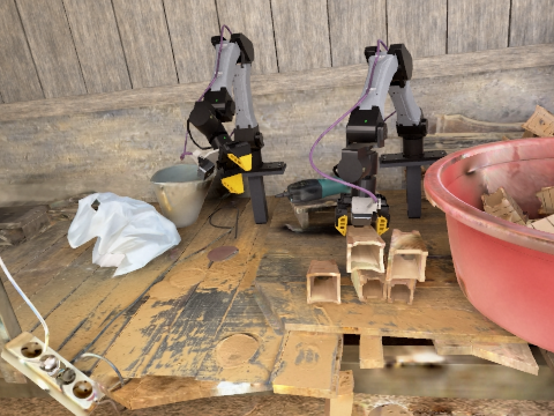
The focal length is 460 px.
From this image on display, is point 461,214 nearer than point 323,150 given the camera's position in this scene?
Yes

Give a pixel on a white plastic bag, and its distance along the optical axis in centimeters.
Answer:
(119,232), 145.1 centimeters

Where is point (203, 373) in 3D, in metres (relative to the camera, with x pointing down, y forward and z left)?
(0.341, 0.948, 0.151)

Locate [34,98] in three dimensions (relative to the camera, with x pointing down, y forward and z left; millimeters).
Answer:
(-459, 1937, 1021)

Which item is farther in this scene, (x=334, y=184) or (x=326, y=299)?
(x=334, y=184)

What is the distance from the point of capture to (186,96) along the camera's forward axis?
1800mm

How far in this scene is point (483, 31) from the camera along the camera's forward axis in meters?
1.56

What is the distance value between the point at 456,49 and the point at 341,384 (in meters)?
1.23

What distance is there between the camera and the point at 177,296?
1.24 metres

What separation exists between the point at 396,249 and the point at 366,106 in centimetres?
32.6

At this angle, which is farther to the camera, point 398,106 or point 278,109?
point 278,109

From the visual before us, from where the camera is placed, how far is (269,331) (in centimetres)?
105.0

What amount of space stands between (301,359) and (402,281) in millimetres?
297

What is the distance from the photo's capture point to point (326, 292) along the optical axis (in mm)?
1119

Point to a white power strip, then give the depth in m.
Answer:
[60, 371], 0.962 m

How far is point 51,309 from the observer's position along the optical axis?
4.139 ft

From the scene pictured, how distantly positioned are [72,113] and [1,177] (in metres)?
0.49

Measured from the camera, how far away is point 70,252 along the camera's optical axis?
1596 millimetres

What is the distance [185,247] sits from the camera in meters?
1.51
